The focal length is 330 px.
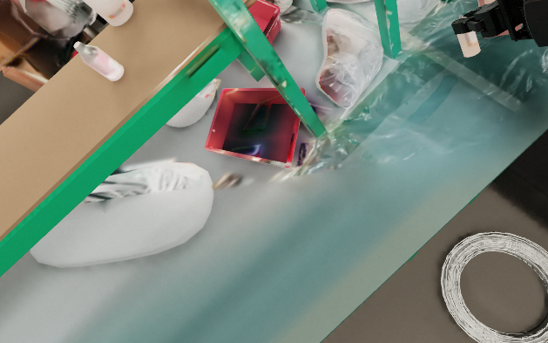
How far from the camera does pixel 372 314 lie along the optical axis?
1486mm

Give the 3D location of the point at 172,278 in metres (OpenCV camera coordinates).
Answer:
(-0.312, 0.328, 1.065)

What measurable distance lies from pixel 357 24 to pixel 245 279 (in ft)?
2.730

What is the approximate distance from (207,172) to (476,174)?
80.0 cm

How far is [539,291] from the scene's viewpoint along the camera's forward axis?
4.213 feet

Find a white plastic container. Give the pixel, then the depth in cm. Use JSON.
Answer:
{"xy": [100, 1], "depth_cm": 66.1}

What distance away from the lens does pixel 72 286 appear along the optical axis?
1207 millimetres

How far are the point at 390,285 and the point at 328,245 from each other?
2.470 ft

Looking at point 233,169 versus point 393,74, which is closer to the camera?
point 393,74

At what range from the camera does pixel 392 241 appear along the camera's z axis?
85.1 centimetres

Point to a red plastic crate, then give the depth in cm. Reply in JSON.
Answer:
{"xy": [267, 117], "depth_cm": 111.1}

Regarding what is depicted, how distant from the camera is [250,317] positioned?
93.4 centimetres

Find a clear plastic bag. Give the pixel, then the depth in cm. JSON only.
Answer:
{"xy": [351, 33], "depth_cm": 97.0}

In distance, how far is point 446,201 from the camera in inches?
32.63

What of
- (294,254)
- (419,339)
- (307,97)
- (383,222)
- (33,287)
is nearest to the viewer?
(383,222)

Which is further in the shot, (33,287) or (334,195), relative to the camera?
(33,287)

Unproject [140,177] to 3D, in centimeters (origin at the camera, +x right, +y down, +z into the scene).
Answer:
(-47.5, 1.7, 121.1)

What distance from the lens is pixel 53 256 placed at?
1.234 m

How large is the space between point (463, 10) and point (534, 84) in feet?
1.032

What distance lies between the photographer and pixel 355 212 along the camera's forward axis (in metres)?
0.908
